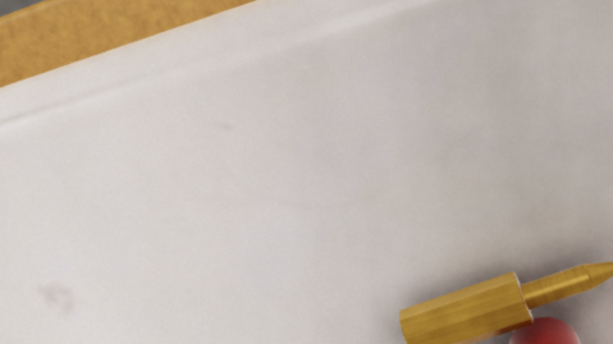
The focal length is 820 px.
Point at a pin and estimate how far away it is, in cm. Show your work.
Position in the image: (424, 320)
Endpoints: (503, 274), (521, 328)
Apparent size = √((521 − 503)² + (328 − 274)²) = 57 px
Actual size ≈ 1.3 cm
Distance = focal length × actual size / apparent size = 820 × 1.3 / 57 = 18.7 cm
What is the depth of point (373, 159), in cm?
18.7
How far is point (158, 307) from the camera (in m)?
0.217
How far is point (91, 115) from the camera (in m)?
0.197
